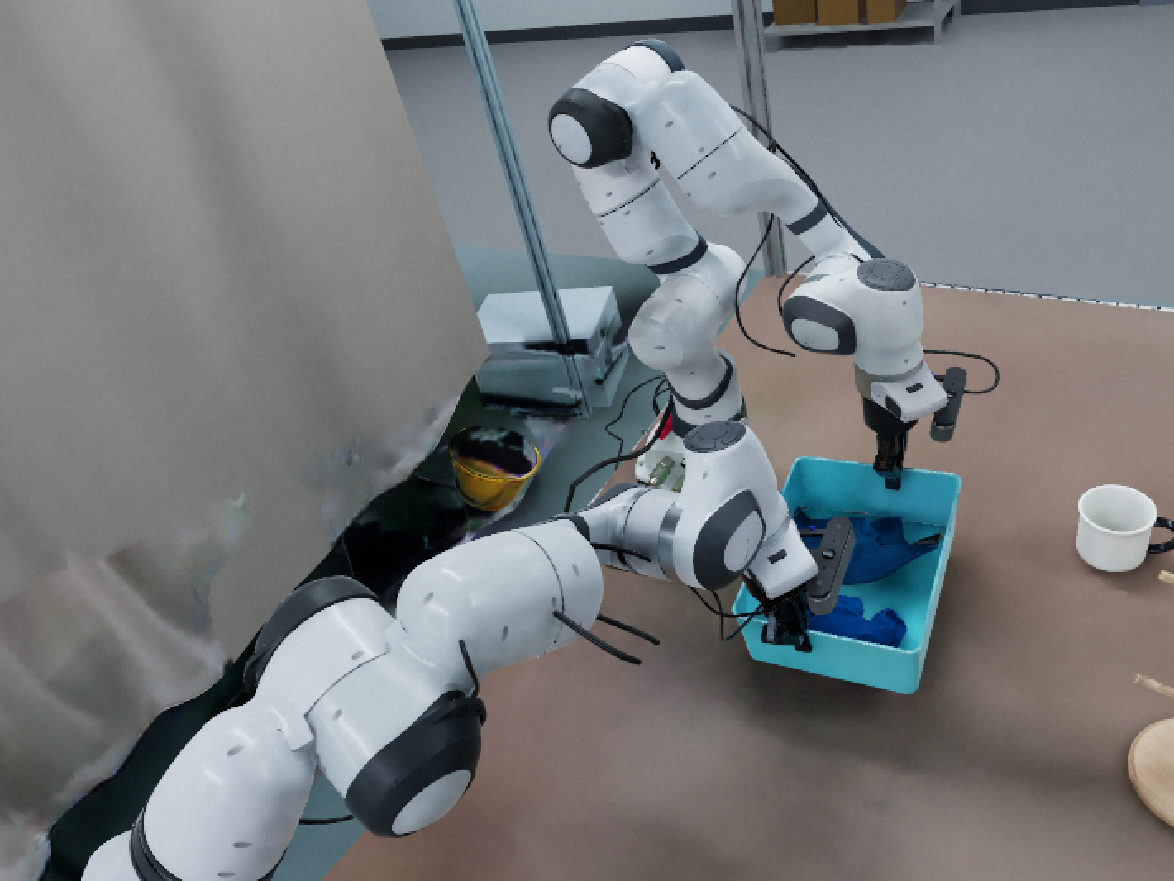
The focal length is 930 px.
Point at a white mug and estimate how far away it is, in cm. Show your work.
Pixel: (1100, 534)
Edges: (1128, 487), (1128, 569)
Span in the image = 569 − 487 = 82 px
Physical span ≈ 11.4 cm
Depth = focal length × physical span / span in the image = 930 × 11.4 / 82 = 129.3 cm
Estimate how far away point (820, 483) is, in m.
1.429
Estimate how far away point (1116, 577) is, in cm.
129.7
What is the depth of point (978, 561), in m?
1.372
